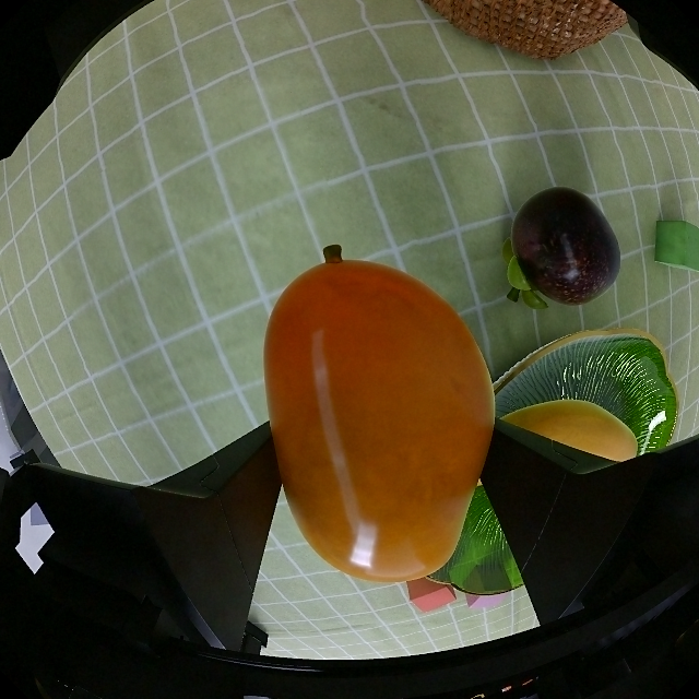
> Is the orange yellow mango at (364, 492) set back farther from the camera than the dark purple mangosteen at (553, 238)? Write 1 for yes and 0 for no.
0
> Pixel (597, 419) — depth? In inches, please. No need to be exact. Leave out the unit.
7
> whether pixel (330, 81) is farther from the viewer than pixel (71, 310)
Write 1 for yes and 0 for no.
0
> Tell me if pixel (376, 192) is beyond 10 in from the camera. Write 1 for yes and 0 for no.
0
